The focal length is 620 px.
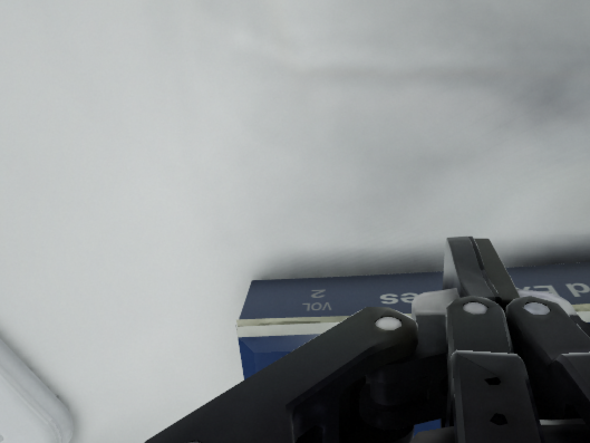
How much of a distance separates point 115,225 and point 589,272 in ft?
0.66

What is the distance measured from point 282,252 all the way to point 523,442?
19.2 cm

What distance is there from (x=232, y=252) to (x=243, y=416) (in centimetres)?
17.8

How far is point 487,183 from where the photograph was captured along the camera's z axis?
0.828ft

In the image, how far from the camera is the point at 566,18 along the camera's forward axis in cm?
22.8

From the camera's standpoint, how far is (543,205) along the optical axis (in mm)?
254

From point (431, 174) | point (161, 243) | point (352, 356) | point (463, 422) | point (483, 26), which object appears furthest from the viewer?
point (161, 243)

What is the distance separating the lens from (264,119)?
25.1cm

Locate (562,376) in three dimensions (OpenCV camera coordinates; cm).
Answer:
(4.4, 2.5, 9.9)

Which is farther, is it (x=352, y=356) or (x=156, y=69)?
(x=156, y=69)

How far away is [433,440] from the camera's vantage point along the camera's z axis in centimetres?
9.5

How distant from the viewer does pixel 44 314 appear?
0.951 feet

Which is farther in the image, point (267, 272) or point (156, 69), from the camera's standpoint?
point (267, 272)

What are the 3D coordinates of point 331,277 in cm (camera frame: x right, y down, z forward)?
(1.6, 2.4, 27.1)

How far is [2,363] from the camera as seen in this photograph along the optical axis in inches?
11.38

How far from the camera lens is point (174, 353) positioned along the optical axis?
29.2cm

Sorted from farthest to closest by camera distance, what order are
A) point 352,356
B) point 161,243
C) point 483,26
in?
point 161,243 > point 483,26 > point 352,356

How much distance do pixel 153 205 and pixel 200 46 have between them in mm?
70

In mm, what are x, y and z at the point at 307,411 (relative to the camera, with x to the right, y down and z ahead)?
(2, 31, 101)

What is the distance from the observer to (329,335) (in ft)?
0.38

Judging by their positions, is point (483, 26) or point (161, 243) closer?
point (483, 26)

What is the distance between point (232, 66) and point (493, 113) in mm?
105

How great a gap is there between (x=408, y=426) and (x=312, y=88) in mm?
153
